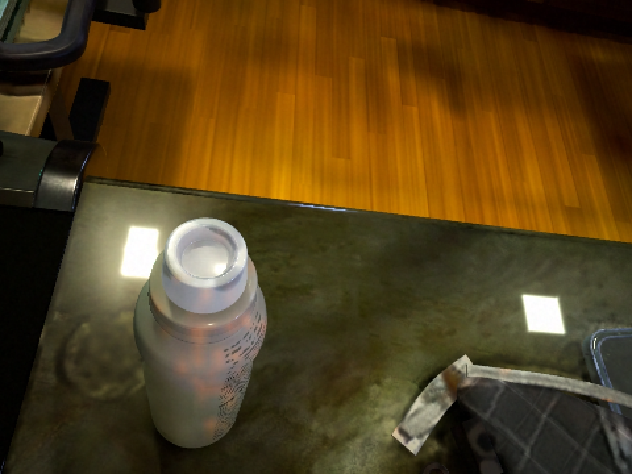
### Is the spray can @ x=175, y=373 less than 10 cm away from where the picture was taken? Return JSON.
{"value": false}

### distance from the grey oven mitt @ x=543, y=423 to pixel x=128, y=140? I need it in centimetres. Roughly is fine. Return JSON.
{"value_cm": 140}

### The grey oven mitt @ x=543, y=423 is how far from the camera? I need it in centimetres. Roughly is fine. Return JSON.
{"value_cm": 38}

### distance camera pixel x=562, y=303
I need it in centimetres. Roughly is fine. Return JSON.
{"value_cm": 45}

### Who is nearer to the camera, pixel x=273, y=45 or pixel x=88, y=165? Return JSON.
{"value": "pixel x=88, y=165"}

### what is distance of pixel x=128, y=140 to the camera
I need it in centimetres. Roughly is fine. Return JSON.
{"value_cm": 155}

### How much distance lies between the spray can @ x=175, y=373 and pixel x=400, y=464, point to point? I need it in centimetres. Roughly is fine. Return JSON.
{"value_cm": 20}

### Taking pixel x=124, y=300 as the reference, how far behind it is pixel x=170, y=79 in depth? I need it in centimetres. Roughly is fine. Return JSON.
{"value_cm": 130}

